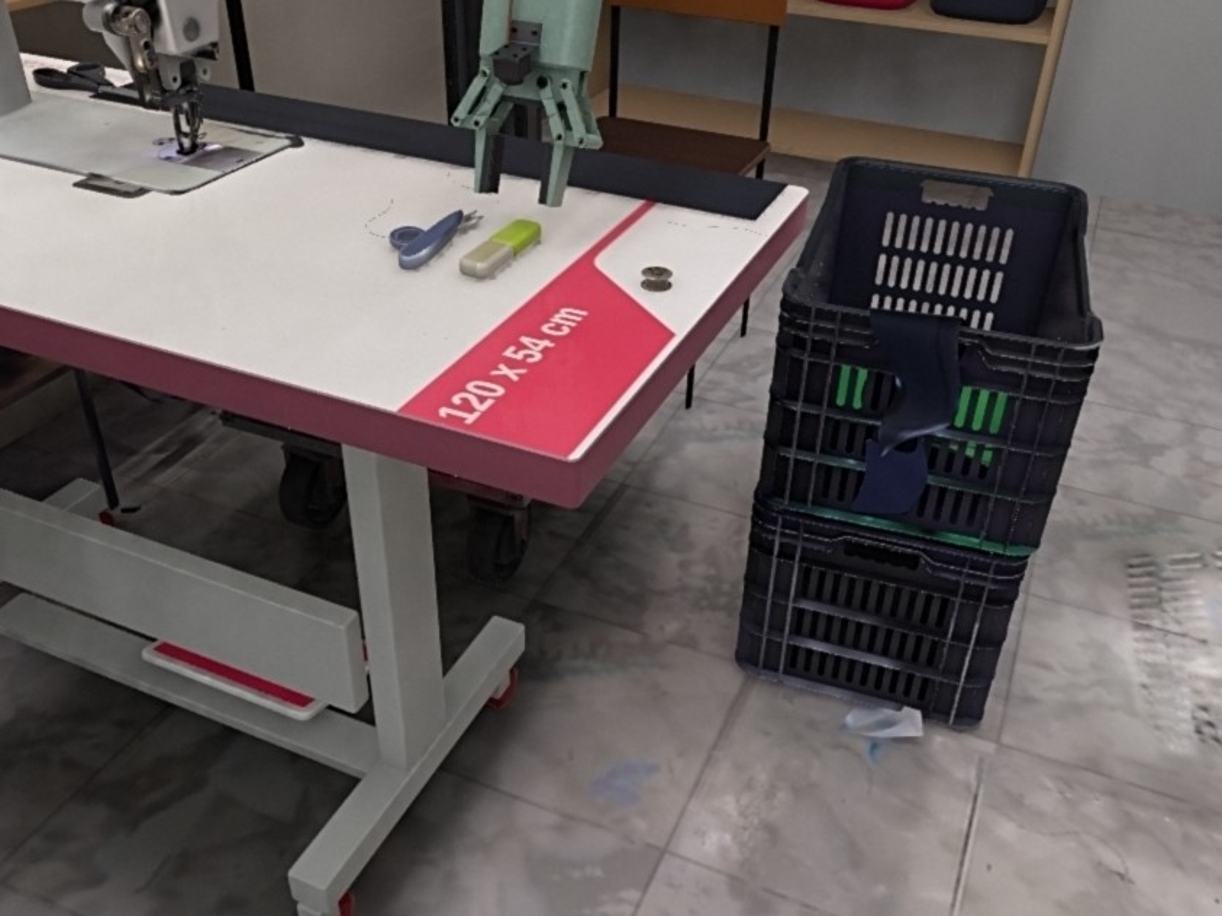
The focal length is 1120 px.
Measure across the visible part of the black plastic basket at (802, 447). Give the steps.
True size ≈ 36.0 cm
Edges: (778, 316), (1089, 380)
Size in pixels = √((1089 − 778)² + (380 − 316)²) = 318 px
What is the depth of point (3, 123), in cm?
119.7
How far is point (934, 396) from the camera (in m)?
1.295
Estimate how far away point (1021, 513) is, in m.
1.391
